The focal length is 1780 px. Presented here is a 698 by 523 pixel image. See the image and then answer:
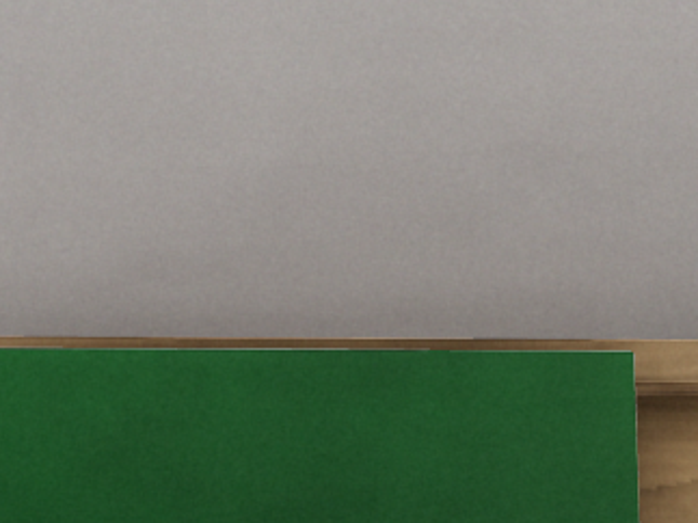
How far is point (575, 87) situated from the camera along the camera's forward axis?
0.658 feet

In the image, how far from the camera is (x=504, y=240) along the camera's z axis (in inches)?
7.72

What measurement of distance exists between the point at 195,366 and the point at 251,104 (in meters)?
0.077

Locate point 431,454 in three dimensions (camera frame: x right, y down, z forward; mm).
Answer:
(6, 14, 125)

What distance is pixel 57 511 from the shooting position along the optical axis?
122mm

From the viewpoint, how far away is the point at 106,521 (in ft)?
0.400

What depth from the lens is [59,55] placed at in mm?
197

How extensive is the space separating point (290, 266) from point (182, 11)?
3.1cm

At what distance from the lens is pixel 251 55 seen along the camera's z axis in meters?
0.198

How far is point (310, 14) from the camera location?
0.200 m

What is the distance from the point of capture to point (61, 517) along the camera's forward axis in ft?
0.399

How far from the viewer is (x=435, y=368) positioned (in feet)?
0.414

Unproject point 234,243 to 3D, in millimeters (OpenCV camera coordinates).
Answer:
(-12, -2, 194)

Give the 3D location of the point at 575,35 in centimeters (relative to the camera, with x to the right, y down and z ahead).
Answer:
(2.5, -2.5, 20.2)
